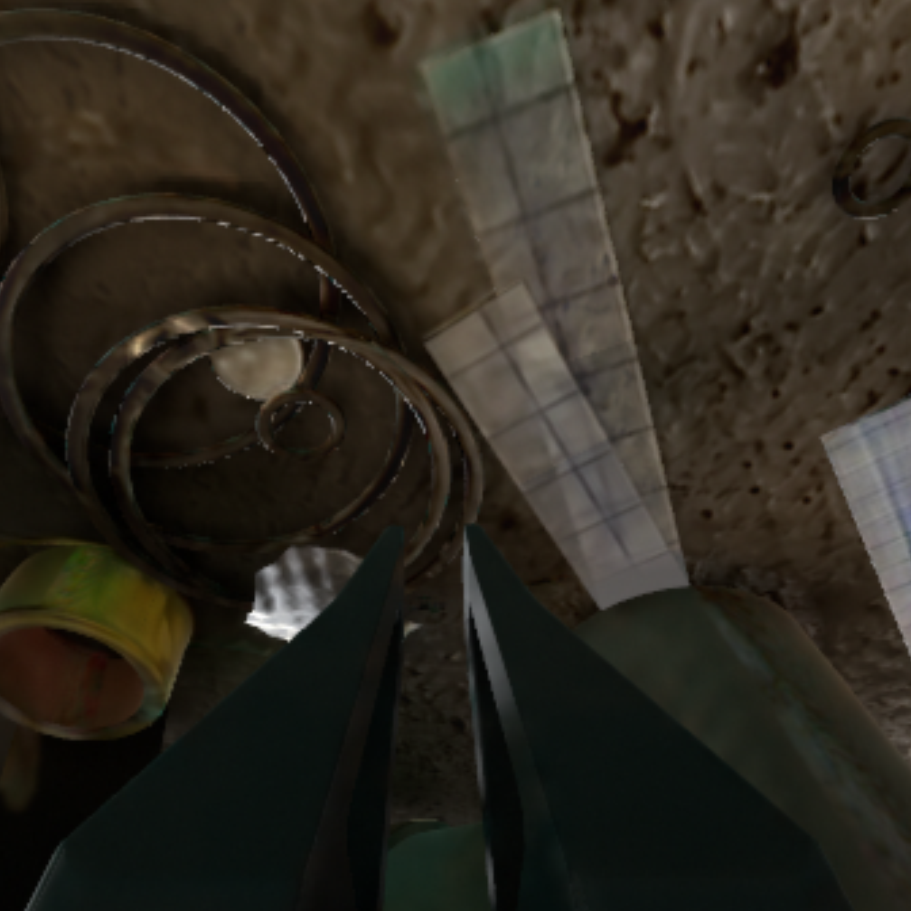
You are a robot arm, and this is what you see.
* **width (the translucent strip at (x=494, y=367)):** 26 mm
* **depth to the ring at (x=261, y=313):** 117 mm
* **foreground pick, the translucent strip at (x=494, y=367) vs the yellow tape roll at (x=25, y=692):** The translucent strip
